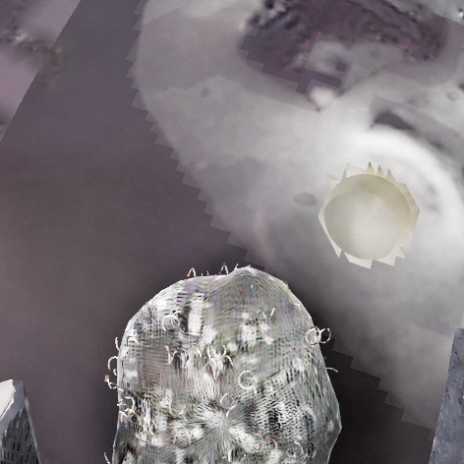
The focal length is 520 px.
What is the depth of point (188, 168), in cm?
15.4
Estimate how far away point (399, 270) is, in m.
0.15
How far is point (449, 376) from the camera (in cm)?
9.1
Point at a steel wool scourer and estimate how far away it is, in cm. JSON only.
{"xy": [193, 414], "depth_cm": 9.8}
